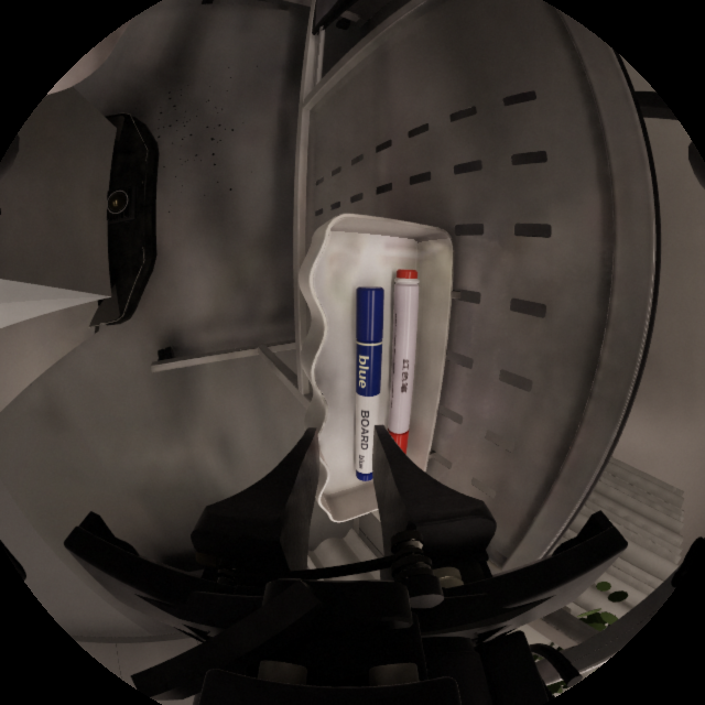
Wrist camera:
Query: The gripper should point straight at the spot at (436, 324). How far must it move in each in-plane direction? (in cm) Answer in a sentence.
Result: To center the spot at (436, 324) on the tool axis, the gripper moves 5.8 centimeters to the right and 4.3 centimeters up.
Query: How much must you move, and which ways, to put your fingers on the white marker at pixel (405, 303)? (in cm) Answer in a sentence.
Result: In the tool frame, the white marker at pixel (405, 303) is offset from the fingertips by 3.6 centimeters to the right, 5.7 centimeters up and 5.8 centimeters forward.
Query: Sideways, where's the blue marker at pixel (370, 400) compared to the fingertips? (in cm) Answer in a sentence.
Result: The TCP must translate sideways to align with the blue marker at pixel (370, 400), by 1.5 centimeters to the right.
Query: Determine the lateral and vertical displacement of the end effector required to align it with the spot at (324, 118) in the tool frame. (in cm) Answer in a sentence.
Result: The sideways and vertical offset from the gripper's axis to the spot at (324, 118) is 2.7 centimeters to the left and 27.2 centimeters up.
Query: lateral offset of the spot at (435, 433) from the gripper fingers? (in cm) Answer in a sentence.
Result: Lining my fingers up with the spot at (435, 433) takes a sideways move of 6.5 centimeters to the right.
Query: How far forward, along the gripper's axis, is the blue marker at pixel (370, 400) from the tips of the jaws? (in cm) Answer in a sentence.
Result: Along where the gripper points, the separation between its tips and the blue marker at pixel (370, 400) is 4.8 centimeters.
